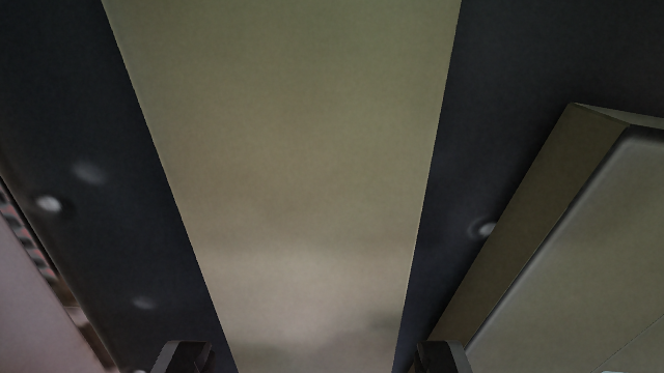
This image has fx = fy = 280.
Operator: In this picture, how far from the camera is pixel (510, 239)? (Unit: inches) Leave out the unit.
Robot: 4.1
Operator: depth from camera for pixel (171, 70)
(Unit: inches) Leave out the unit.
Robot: 2.4
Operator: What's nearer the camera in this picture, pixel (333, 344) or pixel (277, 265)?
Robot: pixel (277, 265)
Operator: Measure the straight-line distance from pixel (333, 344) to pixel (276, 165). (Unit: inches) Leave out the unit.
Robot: 3.4
